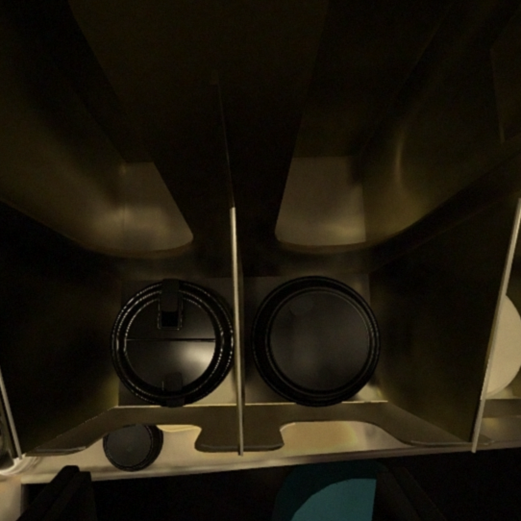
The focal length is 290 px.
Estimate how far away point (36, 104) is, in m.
0.14
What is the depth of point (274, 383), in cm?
19.4
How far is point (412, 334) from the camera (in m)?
0.17
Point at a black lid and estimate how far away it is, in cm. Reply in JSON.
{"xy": [295, 357], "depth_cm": 18.4}
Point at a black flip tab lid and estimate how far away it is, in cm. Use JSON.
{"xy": [167, 310], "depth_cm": 19.5}
